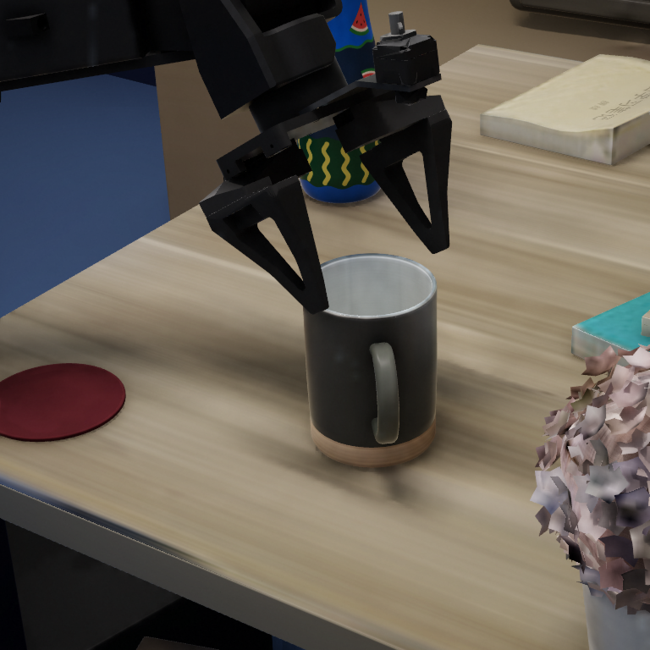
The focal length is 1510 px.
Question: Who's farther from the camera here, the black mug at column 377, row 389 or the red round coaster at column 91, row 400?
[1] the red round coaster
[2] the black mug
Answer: 1

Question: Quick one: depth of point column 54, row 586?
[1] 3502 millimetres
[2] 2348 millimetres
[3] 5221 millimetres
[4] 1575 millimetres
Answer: 4

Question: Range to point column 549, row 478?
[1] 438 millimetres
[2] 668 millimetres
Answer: 2

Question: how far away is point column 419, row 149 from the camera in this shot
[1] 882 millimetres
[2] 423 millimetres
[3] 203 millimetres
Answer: 1

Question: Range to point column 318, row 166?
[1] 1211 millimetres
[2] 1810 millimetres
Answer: 1

